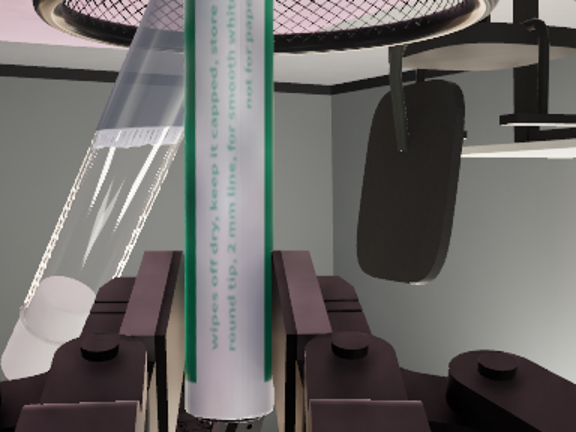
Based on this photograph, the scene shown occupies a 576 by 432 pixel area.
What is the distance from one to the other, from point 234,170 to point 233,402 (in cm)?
4.0

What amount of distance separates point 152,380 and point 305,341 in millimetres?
22

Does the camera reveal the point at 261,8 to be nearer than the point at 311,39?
Yes

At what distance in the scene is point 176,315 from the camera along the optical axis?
0.457 ft

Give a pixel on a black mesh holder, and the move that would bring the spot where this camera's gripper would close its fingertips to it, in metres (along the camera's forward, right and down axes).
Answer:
(396, 30), offset (0.049, 0.036, -0.060)

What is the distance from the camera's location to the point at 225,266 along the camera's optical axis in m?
0.150

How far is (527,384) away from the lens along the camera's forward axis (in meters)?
0.108

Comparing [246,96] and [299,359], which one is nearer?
[299,359]

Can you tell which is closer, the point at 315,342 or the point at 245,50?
the point at 315,342

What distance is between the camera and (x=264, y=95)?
0.154 metres

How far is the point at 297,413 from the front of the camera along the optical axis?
12.3cm

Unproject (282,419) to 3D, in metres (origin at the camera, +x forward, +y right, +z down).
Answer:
(0.130, -0.001, 0.030)

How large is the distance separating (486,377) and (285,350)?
29mm

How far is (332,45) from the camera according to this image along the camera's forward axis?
21.2 centimetres

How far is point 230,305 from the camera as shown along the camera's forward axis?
0.150 metres

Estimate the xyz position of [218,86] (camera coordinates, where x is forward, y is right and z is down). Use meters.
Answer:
(0.151, -0.012, -0.023)

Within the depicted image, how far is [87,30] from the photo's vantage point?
0.187m

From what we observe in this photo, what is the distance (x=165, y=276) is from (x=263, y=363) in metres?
0.025
